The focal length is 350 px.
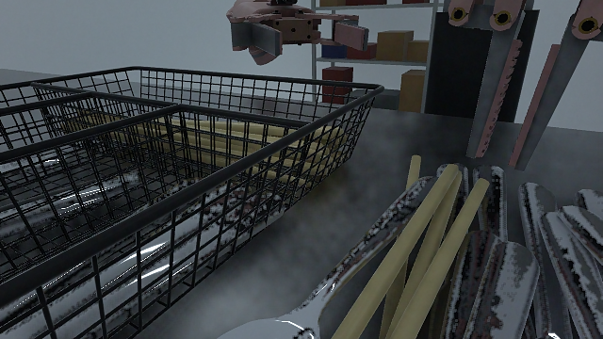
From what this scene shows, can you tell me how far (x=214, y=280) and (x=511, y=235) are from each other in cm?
13.5

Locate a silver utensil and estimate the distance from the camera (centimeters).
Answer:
(587, 229), 13.8 centimeters

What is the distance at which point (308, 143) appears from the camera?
15.9 cm

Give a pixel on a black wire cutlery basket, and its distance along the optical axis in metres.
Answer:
[89,250], 0.073 metres

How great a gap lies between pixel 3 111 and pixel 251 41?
0.223 metres

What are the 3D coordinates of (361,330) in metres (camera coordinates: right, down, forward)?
(0.017, 0.045, 0.098)

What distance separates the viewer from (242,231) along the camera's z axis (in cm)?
14.4

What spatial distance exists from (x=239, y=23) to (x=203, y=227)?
0.942ft

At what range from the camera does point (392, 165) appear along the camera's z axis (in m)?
0.240

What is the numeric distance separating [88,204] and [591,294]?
210 millimetres

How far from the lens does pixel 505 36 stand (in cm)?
15.6

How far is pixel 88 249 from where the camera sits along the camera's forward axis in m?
0.073

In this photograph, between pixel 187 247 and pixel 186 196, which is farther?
pixel 187 247

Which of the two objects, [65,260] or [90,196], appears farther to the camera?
[90,196]

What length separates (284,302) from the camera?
128 mm

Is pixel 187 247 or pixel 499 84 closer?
pixel 187 247

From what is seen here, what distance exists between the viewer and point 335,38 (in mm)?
384

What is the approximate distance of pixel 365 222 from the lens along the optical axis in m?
0.175

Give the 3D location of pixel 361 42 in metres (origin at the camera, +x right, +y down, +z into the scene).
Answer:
(0.058, -0.123, 0.340)

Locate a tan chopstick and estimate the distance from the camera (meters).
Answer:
(388, 274), 0.115 meters
